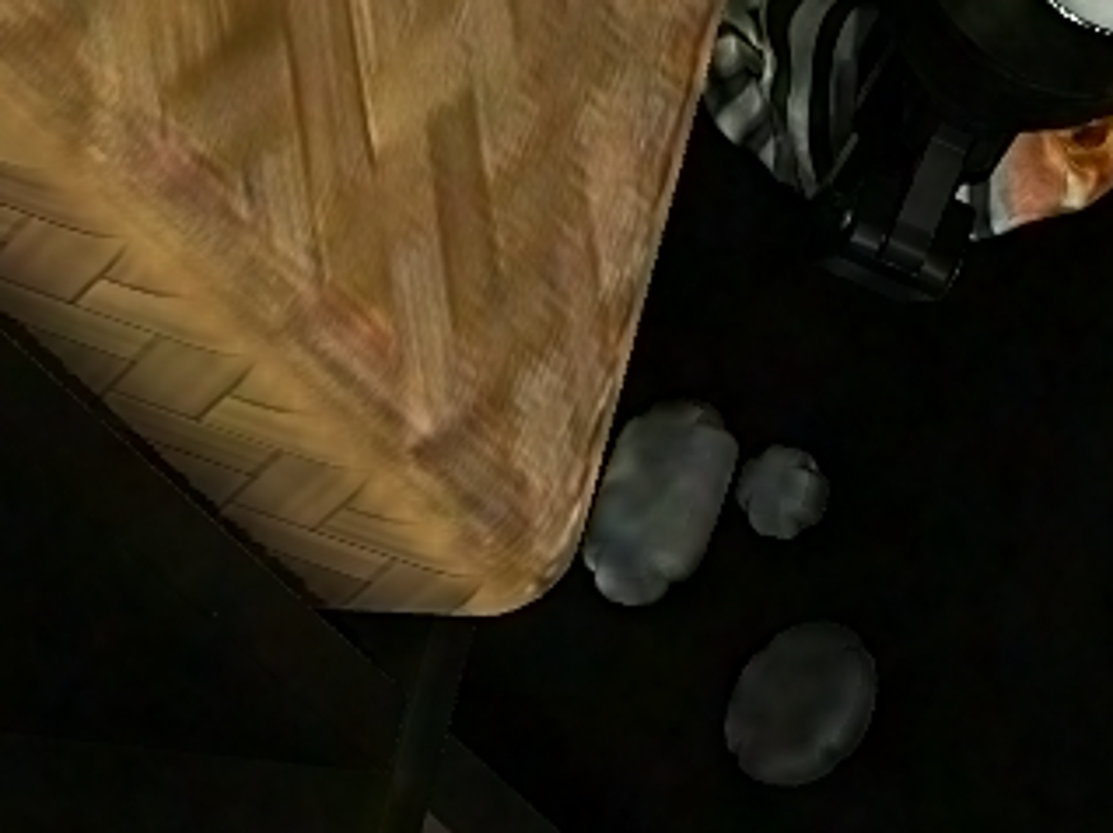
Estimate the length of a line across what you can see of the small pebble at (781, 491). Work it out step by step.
Real span ≈ 2.1 cm
Opposite edges: (758, 455), (806, 528)
Span in pixels = √((806 - 758)² + (528 - 455)²) = 87 px
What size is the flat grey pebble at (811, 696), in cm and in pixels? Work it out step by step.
Real span ≈ 4.0 cm
Opposite edges: (738, 757), (866, 651)
Span in pixels = √((866 - 738)² + (757 - 651)²) = 166 px
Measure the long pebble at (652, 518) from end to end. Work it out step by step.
Real span ≈ 5.5 cm
Opposite edges: (624, 604), (693, 399)
Span in pixels = √((693 - 624)² + (604 - 399)²) = 216 px
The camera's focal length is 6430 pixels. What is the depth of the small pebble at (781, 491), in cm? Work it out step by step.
Depth = focal length · real span / span in pixels = 6430 · 2.1 / 87 = 155.2 cm
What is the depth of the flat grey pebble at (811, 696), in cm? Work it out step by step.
Depth = focal length · real span / span in pixels = 6430 · 4.0 / 166 = 154.9 cm
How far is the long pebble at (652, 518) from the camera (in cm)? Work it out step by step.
Depth = focal length · real span / span in pixels = 6430 · 5.5 / 216 = 163.7 cm
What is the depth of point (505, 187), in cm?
113.6
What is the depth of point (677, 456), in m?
1.580
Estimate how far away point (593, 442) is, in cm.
117.4
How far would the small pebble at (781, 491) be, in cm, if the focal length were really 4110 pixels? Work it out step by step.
Depth = focal length · real span / span in pixels = 4110 · 2.1 / 87 = 99.2 cm
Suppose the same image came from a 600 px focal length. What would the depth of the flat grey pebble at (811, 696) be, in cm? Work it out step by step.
Depth = focal length · real span / span in pixels = 600 · 4.0 / 166 = 14.5 cm
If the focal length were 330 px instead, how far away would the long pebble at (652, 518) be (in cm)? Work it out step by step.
Depth = focal length · real span / span in pixels = 330 · 5.5 / 216 = 8.4 cm
